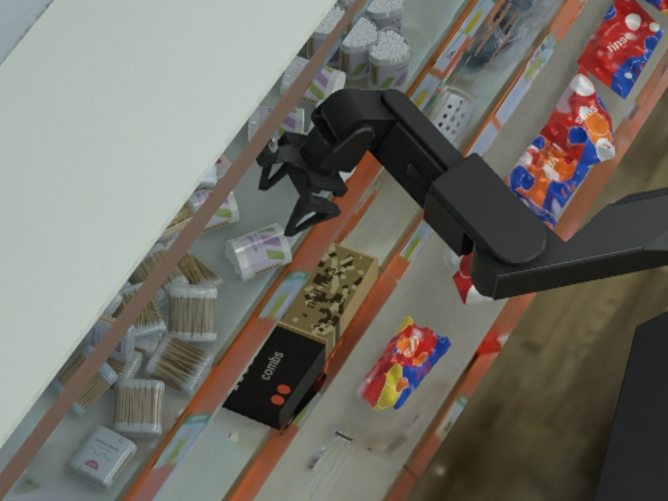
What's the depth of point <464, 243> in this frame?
Looks like 4.22m.
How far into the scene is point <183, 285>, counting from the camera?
About 4.35m from the camera.
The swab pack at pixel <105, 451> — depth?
That's 4.23m.
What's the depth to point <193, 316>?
4.34m, roughly.
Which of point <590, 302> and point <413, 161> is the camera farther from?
That would be point <590, 302>.
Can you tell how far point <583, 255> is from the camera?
Approximately 4.18m.
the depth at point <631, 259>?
About 4.21m.
